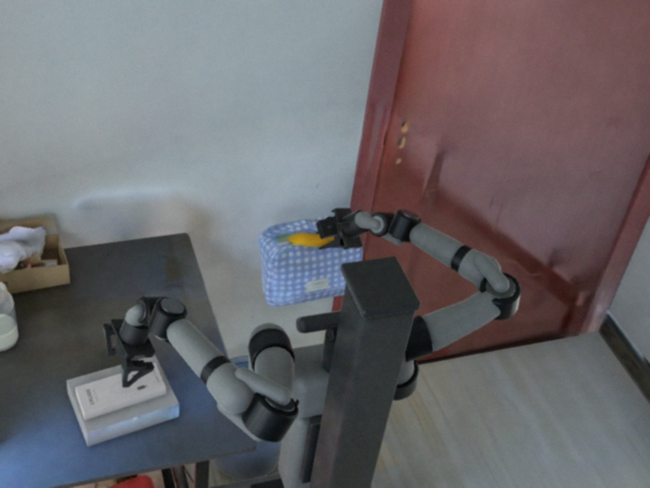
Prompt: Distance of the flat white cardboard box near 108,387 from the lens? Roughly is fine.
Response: Roughly 7ft.

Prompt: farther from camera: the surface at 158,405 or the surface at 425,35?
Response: The surface at 425,35.

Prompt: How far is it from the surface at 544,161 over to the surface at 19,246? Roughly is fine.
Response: Roughly 5ft.

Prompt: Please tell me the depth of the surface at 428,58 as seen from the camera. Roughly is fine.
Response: Roughly 8ft.

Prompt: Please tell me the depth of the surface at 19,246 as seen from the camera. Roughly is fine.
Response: Roughly 7ft.

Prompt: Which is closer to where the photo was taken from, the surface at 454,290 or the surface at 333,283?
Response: The surface at 333,283.

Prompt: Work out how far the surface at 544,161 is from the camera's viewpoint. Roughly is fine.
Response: Roughly 9ft.

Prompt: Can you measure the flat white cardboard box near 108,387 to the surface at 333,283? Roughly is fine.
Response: Roughly 2ft.

